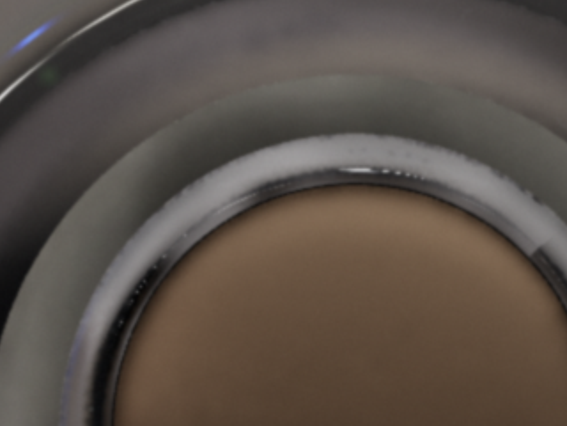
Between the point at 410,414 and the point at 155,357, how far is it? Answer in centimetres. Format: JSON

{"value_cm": 2.0}

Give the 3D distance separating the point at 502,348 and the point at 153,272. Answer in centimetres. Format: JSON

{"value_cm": 2.7}

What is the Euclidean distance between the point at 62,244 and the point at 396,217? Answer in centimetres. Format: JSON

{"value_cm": 4.2}

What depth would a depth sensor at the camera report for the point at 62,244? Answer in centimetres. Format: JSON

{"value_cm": 13.7}

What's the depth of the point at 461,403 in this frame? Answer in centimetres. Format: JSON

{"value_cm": 10.4}

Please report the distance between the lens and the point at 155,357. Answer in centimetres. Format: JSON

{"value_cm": 10.7}

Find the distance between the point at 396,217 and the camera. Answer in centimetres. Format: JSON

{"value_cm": 10.8}

